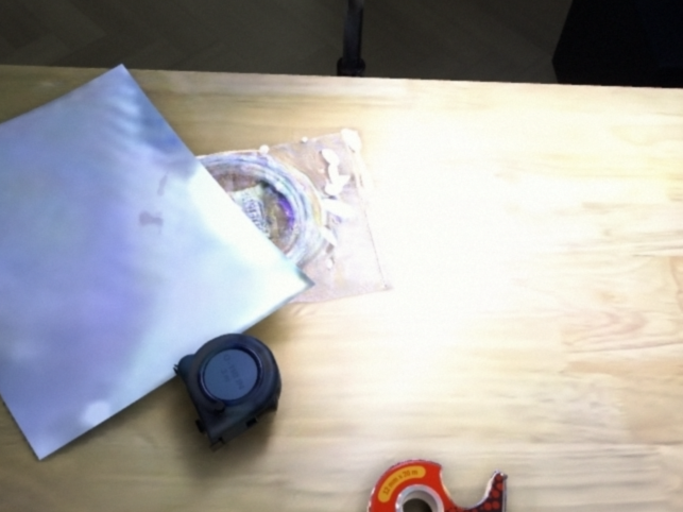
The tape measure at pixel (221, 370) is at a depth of 0.452 meters.
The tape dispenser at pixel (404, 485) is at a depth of 0.434 meters.
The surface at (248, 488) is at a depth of 0.445 meters.
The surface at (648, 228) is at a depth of 0.568 meters.
